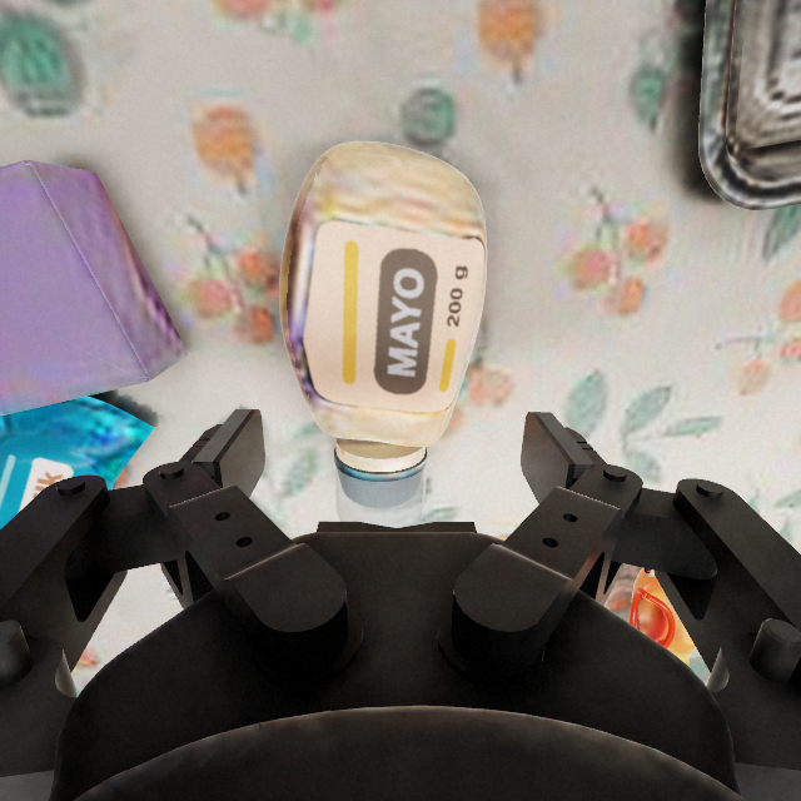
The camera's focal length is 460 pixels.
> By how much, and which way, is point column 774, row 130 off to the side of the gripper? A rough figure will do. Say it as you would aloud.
Right sixteen centimetres
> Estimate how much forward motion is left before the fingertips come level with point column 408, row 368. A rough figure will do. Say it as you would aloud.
Three centimetres
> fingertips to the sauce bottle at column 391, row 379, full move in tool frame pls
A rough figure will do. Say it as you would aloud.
Left zero centimetres / up one centimetre / forward three centimetres
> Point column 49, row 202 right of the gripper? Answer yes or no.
No
